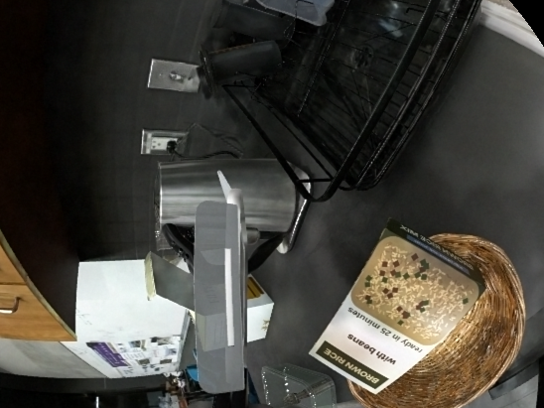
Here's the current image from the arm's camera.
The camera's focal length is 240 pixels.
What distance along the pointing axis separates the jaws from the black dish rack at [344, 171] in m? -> Approximately 0.062 meters
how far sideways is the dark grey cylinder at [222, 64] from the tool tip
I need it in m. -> Left by 0.035 meters
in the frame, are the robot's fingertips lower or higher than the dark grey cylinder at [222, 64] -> Lower
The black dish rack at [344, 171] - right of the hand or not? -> Yes
